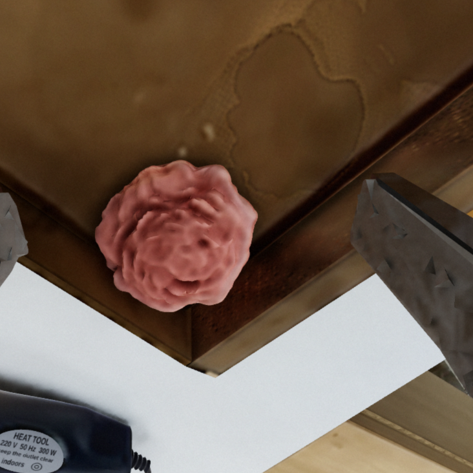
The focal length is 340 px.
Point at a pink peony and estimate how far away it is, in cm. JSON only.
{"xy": [202, 237], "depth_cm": 10.6}
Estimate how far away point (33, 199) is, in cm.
12.3
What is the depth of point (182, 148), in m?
0.114
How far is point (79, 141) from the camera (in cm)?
11.3
